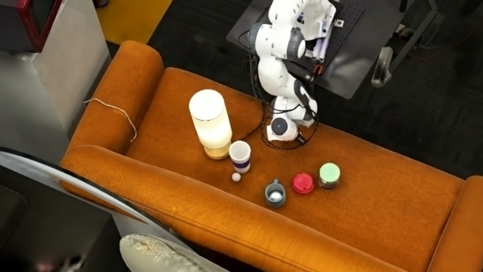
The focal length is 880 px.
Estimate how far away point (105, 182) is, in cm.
331.5
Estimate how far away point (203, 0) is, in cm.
472.3
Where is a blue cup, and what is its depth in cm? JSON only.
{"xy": [271, 192], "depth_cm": 372.8}
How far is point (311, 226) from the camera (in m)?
3.686
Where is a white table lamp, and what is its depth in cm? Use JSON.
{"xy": [217, 129], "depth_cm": 354.9}
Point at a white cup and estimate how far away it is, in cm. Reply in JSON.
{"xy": [243, 157], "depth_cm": 378.2}
